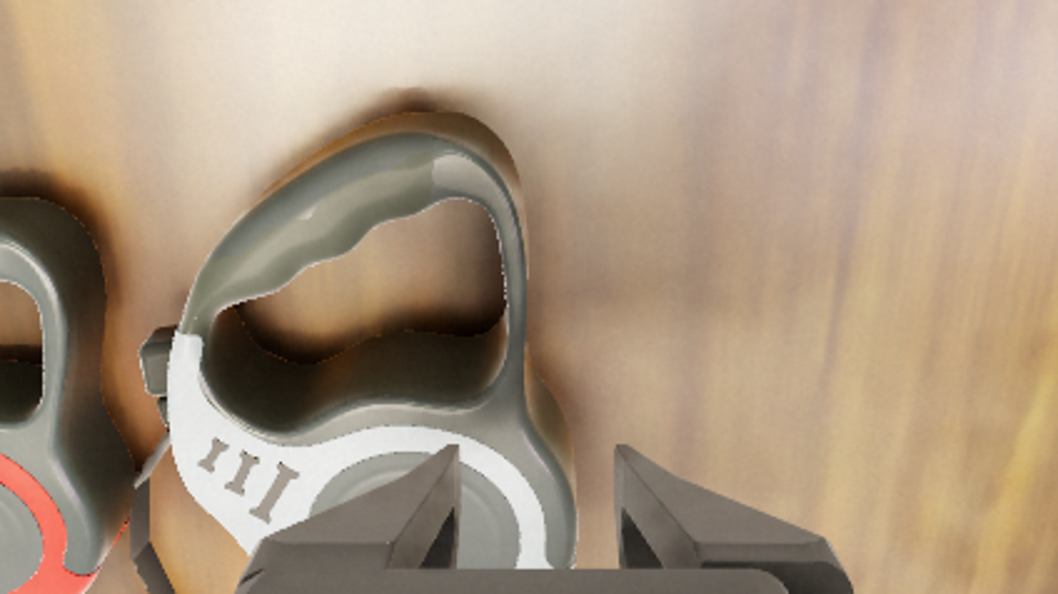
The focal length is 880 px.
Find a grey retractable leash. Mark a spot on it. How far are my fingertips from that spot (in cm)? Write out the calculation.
Where the fingertips would meet: at (537, 471), depth ≈ 19.3 cm
Grey retractable leash: at (228, 433), depth ≈ 22.3 cm
Ahead = object depth - fingertip depth = 22.3 - 19.3 = 3.0 cm
Right of the fingertips ≈ -7.8 cm
Down from the fingertips ≈ 0.0 cm
Straight-line distance = √(ahead² + right² + down²) = √(3.0² + (-7.8)² + 0.0²) = 8.4 cm
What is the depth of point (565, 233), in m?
0.243
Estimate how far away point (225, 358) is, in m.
0.231
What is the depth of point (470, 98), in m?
0.229
